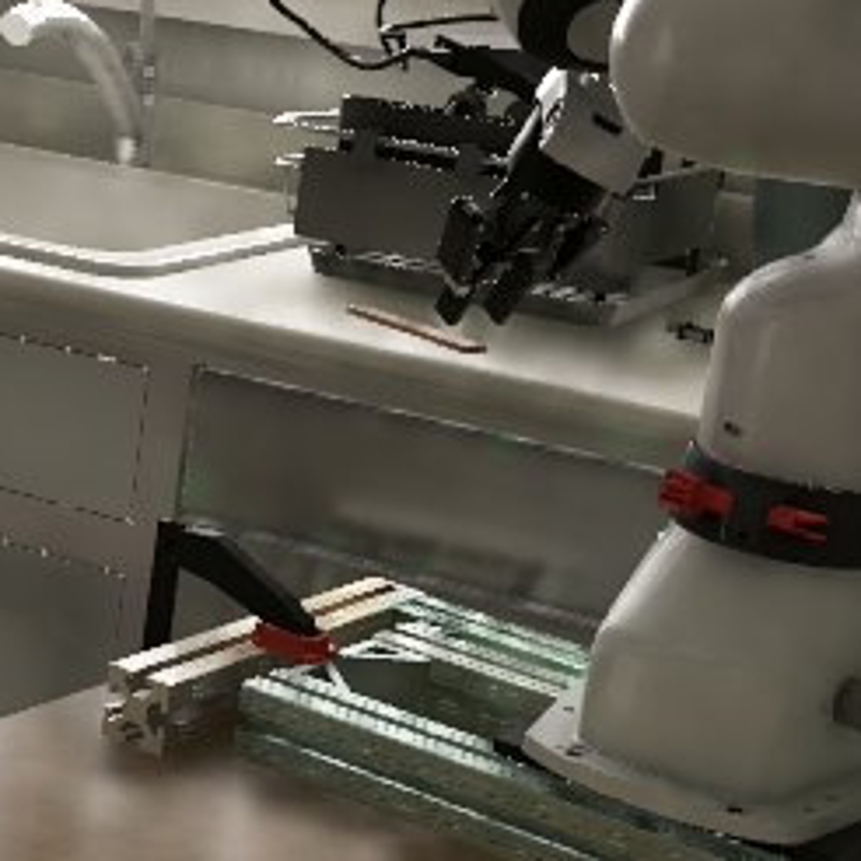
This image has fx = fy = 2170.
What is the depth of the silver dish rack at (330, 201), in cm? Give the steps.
Physical size ≈ 7.5 cm
Edges: (374, 251), (389, 161)
Size in the image = √((389 - 374)² + (251 - 161)²) = 91 px
Depth = focal length × physical size / size in the image = 2170 × 7.5 / 91 = 178.8 cm
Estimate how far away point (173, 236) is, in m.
2.216
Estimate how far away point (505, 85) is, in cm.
148.5
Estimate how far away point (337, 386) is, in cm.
155.3
